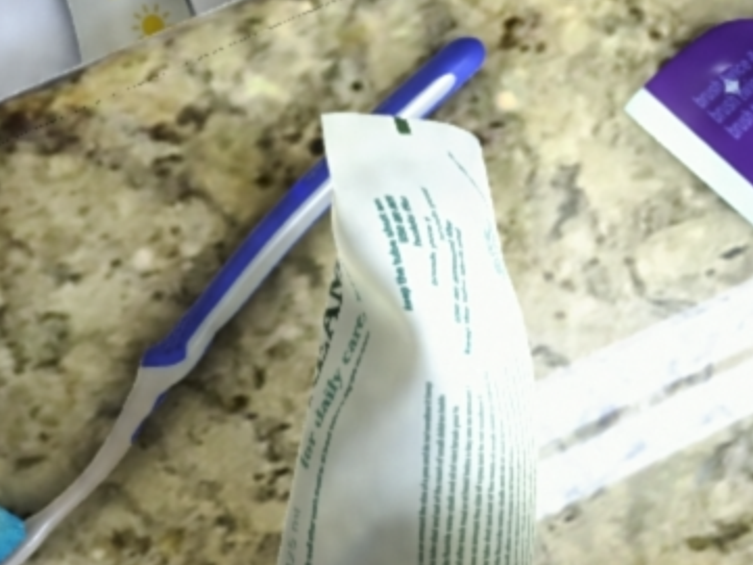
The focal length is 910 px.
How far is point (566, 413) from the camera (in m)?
0.240
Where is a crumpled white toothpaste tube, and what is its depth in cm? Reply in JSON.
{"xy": [397, 353], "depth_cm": 13.7}
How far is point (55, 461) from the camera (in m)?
0.225
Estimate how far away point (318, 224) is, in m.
0.229
